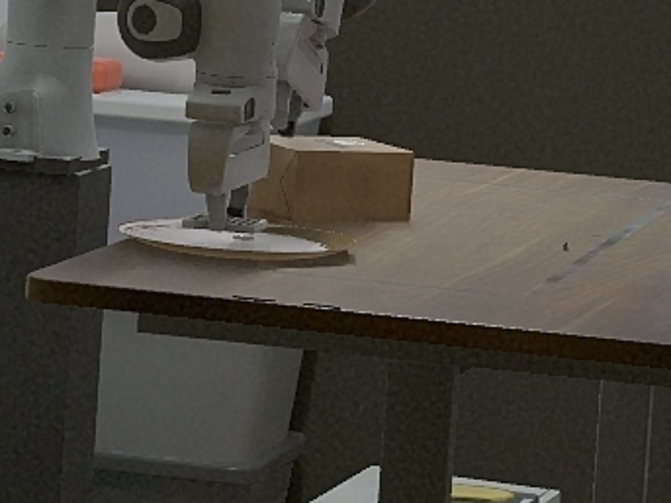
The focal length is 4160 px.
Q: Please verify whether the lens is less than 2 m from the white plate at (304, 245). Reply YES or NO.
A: NO
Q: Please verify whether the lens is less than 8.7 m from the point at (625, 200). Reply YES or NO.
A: YES
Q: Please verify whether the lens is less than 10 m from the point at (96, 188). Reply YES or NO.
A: YES
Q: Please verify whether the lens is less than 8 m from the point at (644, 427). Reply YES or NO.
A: YES
